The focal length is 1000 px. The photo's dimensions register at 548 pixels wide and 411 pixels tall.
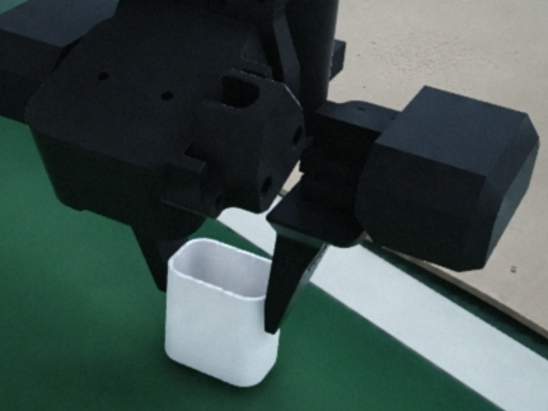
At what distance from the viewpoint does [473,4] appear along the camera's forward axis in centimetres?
74.9

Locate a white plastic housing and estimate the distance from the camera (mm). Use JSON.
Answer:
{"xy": [226, 286], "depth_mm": 391}

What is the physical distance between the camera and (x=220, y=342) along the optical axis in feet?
1.215

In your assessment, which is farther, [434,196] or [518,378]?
[518,378]

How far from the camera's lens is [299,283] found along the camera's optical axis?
1.119 ft

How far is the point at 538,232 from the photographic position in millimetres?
488

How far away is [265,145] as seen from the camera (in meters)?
0.243

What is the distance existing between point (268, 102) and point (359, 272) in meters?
0.220

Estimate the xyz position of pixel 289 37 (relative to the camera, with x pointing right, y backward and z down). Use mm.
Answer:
(4, -280, -47)

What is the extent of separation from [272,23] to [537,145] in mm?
95

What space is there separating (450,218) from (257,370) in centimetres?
12.8

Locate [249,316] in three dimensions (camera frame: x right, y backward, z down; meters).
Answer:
(-0.009, -0.359, 0.040)

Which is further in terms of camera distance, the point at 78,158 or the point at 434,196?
the point at 434,196

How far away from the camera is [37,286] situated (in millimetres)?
418

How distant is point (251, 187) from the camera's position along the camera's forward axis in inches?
9.69

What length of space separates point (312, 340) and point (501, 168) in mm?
151

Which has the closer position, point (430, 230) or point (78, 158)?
point (78, 158)

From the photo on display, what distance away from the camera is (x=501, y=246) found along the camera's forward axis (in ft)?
1.548
